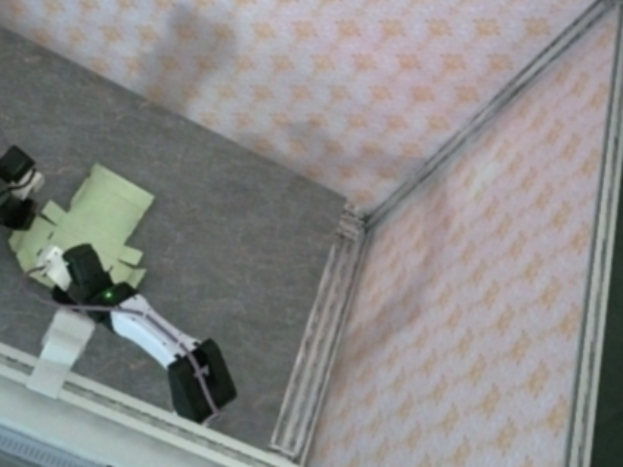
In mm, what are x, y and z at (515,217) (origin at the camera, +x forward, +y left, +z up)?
(1617, -360, 27)

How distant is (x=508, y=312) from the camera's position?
148.6 centimetres

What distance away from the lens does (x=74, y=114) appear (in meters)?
2.14

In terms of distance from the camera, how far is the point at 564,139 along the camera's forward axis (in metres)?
1.57

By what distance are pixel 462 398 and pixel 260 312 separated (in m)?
0.72

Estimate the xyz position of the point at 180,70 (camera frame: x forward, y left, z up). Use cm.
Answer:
(211.6, 29.9, 37.3)

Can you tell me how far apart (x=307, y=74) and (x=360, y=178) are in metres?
0.36

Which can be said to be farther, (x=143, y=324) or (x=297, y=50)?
(x=297, y=50)

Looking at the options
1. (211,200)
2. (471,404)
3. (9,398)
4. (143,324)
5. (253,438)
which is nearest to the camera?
(9,398)

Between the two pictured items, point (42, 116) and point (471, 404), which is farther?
point (42, 116)

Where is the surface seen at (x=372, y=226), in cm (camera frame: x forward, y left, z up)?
(237.6, -15.8, 1.7)

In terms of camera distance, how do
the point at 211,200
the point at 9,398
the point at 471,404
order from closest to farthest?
the point at 9,398, the point at 471,404, the point at 211,200

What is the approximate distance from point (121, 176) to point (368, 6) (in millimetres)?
713

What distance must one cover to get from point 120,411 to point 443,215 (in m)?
1.14

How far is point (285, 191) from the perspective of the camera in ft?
7.49

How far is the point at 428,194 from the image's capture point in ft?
6.97

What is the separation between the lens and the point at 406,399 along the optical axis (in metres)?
1.73

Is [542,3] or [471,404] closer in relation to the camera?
[471,404]

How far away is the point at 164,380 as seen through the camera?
1.98 metres

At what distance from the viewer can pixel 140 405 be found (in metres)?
0.96

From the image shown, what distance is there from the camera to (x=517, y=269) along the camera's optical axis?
152.3cm

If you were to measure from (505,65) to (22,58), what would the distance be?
3.627 ft

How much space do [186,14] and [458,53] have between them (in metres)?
0.58
